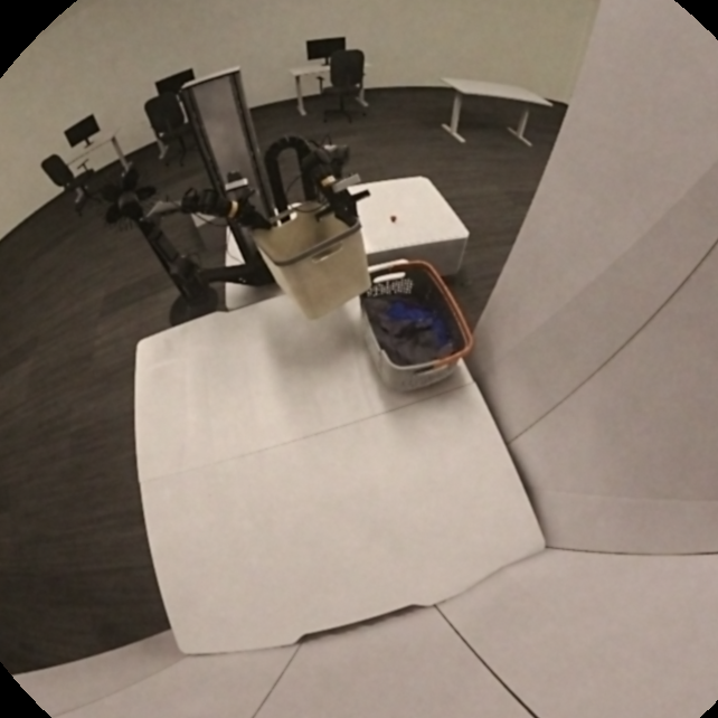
(1) Does the grey plastic basket near (424, 279) lie farther from the camera than the surface at (336, 614)?
Solution: yes
(2) Range to the beige box near (340, 267), in cm?
Solution: 82.4 cm
(3) Estimate how far from the lens the fan near (130, 204) is. (in cm)
Solution: 126.8 cm
(4) Which is the far one, the surface at (693, 418) or the surface at (143, 583)?
Solution: the surface at (143, 583)
(5) Can you tell me whether the surface at (263, 265) or the surface at (530, 659) is closer to the camera?
Solution: the surface at (530, 659)
(6) Less than 230 cm from the camera: is that where the surface at (443, 233) is?
Solution: yes
